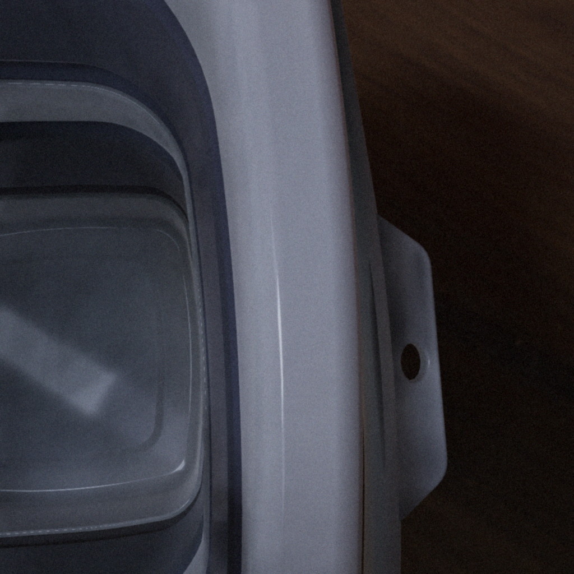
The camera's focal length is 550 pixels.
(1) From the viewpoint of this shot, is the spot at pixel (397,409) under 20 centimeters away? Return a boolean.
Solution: True
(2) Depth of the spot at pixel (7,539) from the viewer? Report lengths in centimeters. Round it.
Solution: 23
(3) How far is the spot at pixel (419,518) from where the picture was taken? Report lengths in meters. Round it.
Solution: 0.28
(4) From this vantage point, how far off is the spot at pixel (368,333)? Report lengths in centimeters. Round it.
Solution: 9
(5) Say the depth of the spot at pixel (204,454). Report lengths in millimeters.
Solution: 158
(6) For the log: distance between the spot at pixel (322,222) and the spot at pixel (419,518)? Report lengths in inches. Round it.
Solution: 10
